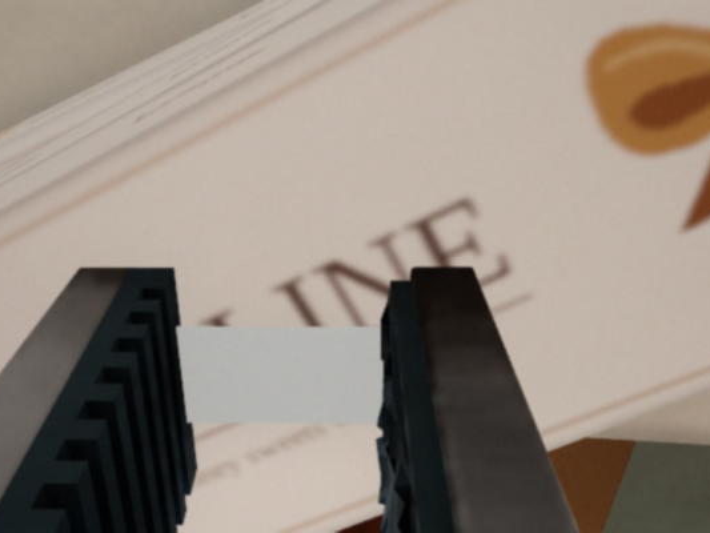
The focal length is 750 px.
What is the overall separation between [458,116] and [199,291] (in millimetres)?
31

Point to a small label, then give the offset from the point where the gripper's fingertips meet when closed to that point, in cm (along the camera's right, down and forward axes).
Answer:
[336, 377], offset (0.6, 0.0, -0.2)

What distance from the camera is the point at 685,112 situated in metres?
0.07

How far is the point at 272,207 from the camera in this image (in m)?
0.07

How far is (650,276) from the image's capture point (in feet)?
0.24

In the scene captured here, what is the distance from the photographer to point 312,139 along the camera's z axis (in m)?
0.07

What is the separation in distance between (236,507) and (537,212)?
0.161 feet

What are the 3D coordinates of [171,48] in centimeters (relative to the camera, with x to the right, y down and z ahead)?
(-3.0, -3.6, 12.3)

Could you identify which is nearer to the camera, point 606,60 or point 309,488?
point 606,60

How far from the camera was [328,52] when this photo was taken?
0.06 m

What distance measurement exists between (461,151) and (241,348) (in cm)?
2.8

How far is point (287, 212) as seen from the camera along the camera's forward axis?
71mm

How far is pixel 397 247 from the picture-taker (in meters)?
0.07

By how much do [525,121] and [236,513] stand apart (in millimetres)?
56

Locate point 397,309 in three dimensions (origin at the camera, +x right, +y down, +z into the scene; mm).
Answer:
(4, 4, 64)

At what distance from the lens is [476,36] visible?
0.06 metres

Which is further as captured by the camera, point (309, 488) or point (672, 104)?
point (309, 488)
